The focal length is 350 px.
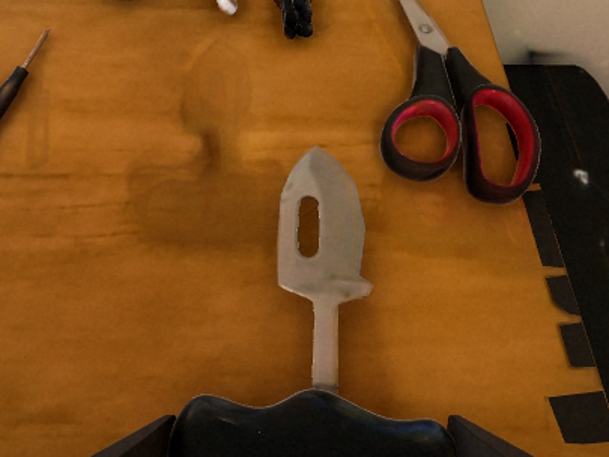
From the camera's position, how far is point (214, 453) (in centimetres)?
8.6

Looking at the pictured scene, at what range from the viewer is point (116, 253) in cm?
15.4

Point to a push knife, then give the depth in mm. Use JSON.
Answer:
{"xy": [328, 451], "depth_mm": 86}

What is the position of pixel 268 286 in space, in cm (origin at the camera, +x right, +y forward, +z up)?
(-1.5, 14.8, -2.5)

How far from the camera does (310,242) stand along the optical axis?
15.7 centimetres

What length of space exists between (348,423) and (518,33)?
0.448 metres

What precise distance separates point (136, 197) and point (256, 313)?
0.080 metres

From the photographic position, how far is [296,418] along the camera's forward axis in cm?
9.0

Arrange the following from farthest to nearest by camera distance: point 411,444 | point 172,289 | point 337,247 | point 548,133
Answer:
point 548,133 > point 172,289 > point 337,247 > point 411,444

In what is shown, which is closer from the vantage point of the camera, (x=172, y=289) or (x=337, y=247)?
(x=337, y=247)

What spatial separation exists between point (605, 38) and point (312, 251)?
454 mm

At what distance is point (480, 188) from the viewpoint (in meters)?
0.158

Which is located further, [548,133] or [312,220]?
[548,133]

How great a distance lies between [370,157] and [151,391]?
14.1 cm

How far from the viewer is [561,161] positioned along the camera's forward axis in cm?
36.0

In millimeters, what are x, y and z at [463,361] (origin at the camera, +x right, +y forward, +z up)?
(63, 135, -53)

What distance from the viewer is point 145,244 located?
156mm

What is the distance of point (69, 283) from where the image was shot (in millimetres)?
149
